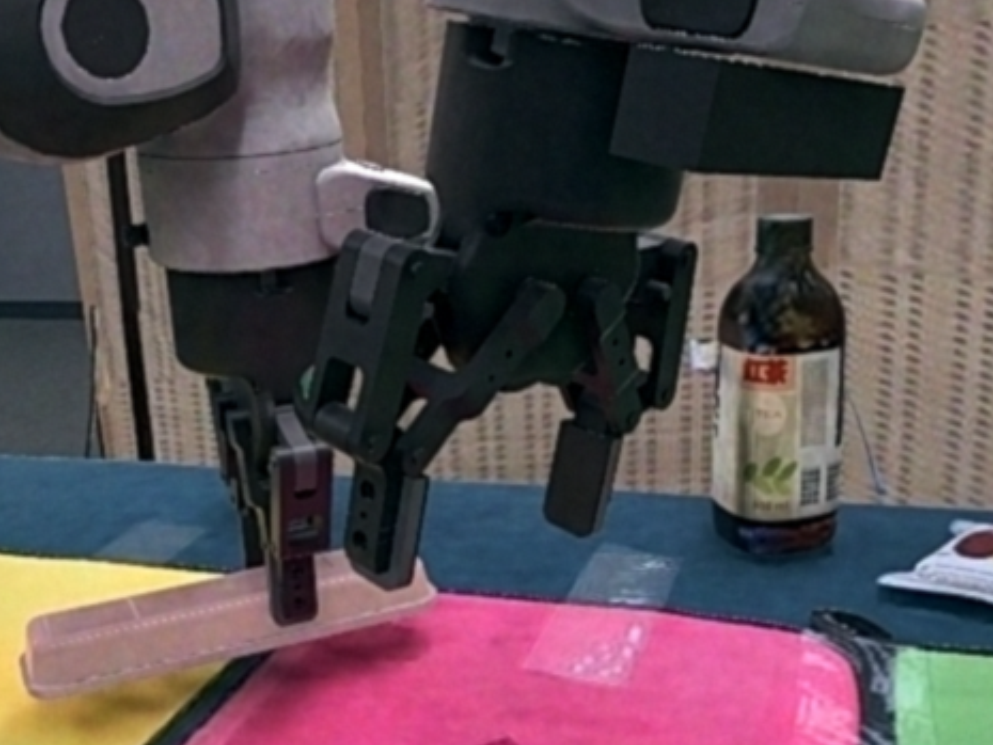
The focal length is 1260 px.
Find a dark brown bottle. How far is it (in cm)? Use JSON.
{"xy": [789, 340], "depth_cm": 68.3}
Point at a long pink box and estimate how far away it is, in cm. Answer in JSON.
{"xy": [178, 641], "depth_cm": 58.8}
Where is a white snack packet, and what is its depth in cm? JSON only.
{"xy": [964, 568], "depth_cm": 66.2}
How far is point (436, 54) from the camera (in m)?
1.344
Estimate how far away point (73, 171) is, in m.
1.671
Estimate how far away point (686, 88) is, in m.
0.284
